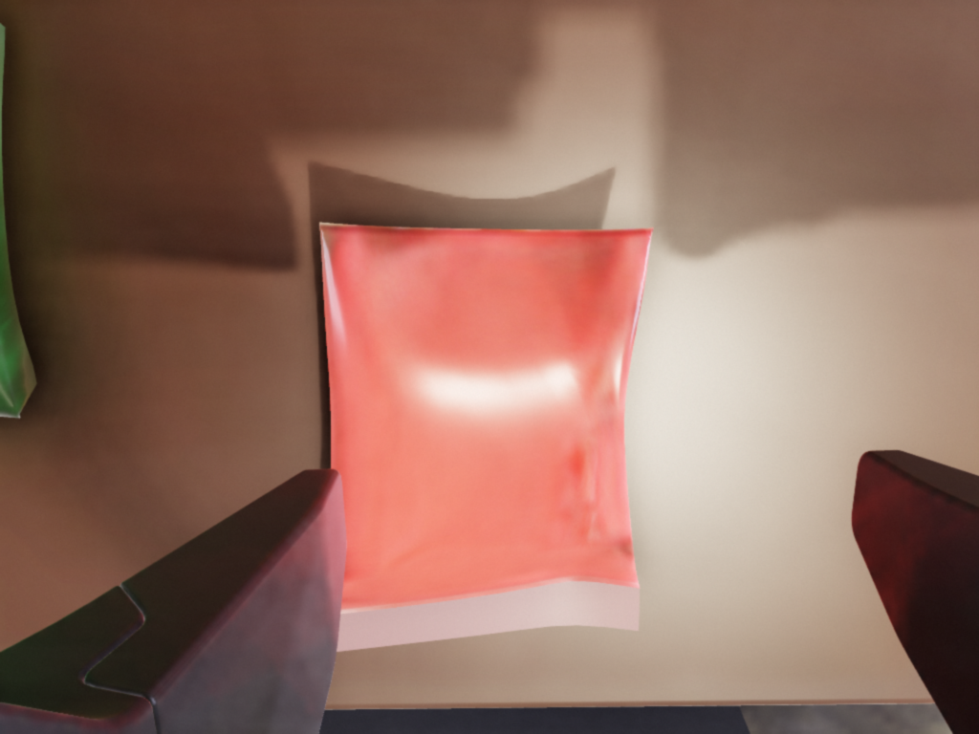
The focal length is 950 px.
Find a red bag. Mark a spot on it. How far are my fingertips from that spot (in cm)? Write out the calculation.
Where the fingertips would meet: pixel (600, 505), depth ≈ 11.0 cm
Red bag: pixel (489, 530), depth ≈ 14.9 cm
Forward = object depth - fingertip depth = 14.9 - 11.0 = 3.9 cm
Right of the fingertips ≈ -1.3 cm
Down from the fingertips ≈ 1.0 cm
Straight-line distance = √(forward² + right² + down²) = √(3.9² + (-1.3)² + 1.0²) = 4.2 cm
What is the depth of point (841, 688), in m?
0.181
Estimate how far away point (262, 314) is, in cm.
15.1
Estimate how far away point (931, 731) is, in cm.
39.4
